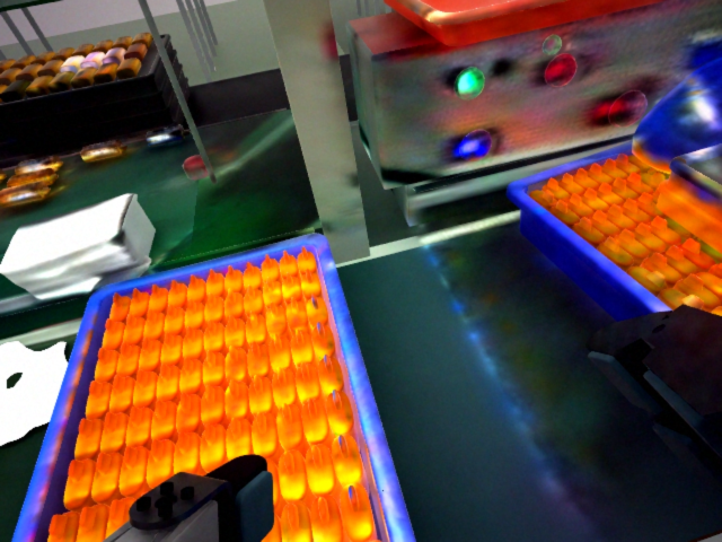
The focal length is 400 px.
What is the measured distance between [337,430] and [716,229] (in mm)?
449

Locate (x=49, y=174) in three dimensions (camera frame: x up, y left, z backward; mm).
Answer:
(182, 590, -760)

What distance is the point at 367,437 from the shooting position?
35.3 centimetres

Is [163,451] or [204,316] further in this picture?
[204,316]

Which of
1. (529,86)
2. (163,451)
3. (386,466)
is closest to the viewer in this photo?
(386,466)

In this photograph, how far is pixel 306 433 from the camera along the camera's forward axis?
14.46 inches

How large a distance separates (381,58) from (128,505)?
0.51 meters

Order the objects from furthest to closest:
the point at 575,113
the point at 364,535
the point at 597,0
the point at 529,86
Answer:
the point at 575,113 → the point at 529,86 → the point at 597,0 → the point at 364,535

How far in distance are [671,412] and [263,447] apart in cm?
32.2

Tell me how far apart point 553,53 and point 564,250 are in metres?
0.24

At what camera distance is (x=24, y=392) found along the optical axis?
52.5 cm

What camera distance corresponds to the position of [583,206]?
1.751ft

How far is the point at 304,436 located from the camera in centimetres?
37.2

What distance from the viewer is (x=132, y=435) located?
384 millimetres

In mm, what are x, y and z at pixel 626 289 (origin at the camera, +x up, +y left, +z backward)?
(-20, -285, -431)

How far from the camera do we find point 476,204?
0.66 metres

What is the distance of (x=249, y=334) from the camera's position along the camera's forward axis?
452 millimetres

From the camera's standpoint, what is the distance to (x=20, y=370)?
0.55 meters

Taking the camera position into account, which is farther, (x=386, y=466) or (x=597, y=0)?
(x=597, y=0)

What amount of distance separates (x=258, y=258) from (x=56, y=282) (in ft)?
0.88

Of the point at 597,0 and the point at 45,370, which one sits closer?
the point at 597,0

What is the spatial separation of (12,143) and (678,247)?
4.184 feet

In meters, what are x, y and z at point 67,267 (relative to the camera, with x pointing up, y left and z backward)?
(0.005, 0.380, -0.520)
